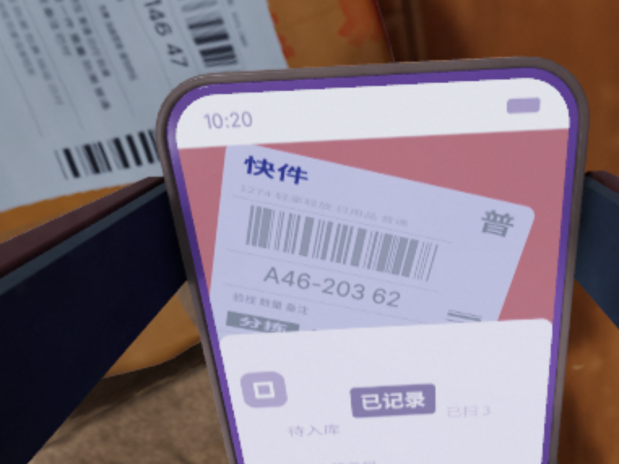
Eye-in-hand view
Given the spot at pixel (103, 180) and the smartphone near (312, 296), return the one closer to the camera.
the smartphone near (312, 296)
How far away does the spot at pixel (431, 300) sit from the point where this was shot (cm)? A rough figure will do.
9 centimeters
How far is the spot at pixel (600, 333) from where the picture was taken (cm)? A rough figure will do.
29 centimeters
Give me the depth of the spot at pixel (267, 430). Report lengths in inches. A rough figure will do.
4 inches
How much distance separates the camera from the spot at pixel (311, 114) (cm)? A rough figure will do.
8 centimeters
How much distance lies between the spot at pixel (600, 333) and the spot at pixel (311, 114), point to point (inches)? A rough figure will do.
12 inches
